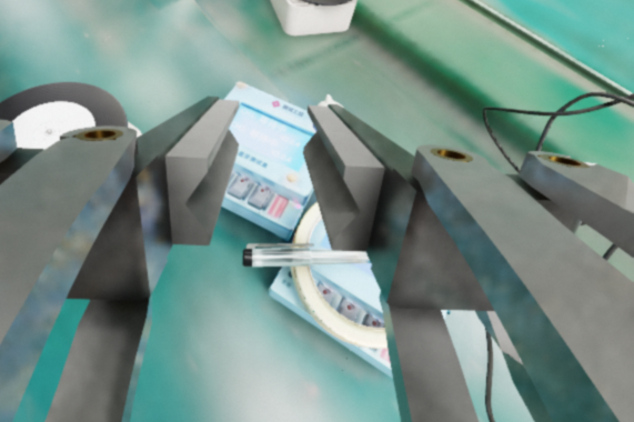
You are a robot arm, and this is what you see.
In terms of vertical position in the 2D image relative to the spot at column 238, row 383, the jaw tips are further up.
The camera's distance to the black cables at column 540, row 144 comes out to 22.3 cm.
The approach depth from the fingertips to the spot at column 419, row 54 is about 32.9 cm.
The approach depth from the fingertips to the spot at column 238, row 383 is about 1.6 cm.
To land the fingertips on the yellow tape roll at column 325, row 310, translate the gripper 2.9 cm to the right, 10.7 cm down and 1.2 cm forward.
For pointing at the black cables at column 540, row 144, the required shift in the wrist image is down.
